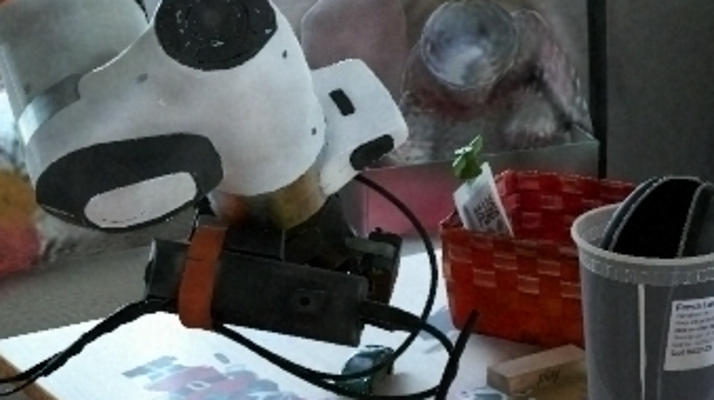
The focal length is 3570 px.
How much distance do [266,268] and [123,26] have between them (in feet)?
0.576

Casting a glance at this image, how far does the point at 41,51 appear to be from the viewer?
2.136 meters

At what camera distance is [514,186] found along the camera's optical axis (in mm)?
2628

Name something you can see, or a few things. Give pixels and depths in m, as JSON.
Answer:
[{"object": "plush toy", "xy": [458, 32], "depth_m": 3.867}, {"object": "translucent plastic container", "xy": [645, 321], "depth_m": 2.328}]

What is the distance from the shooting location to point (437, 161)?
389.0 cm

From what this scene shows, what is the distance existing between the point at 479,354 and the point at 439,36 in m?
1.383

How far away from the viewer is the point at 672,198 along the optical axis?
94.50 inches

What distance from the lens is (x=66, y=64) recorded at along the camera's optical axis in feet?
6.966

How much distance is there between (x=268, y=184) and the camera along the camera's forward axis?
7.102 ft

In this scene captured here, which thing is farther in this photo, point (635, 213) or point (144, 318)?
point (144, 318)

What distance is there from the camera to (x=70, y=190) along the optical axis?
210.7 cm

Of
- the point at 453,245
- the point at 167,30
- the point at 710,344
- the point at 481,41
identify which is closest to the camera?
the point at 167,30

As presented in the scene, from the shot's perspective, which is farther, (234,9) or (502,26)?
(502,26)

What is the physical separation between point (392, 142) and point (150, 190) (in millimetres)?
179

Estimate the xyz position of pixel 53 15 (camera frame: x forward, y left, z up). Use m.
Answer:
(2.143, 0.182, 0.111)

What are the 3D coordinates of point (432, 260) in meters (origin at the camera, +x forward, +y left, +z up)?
(2.225, -0.047, -0.037)

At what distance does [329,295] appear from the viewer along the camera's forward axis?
218.0 cm

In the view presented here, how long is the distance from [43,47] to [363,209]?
176.1 centimetres
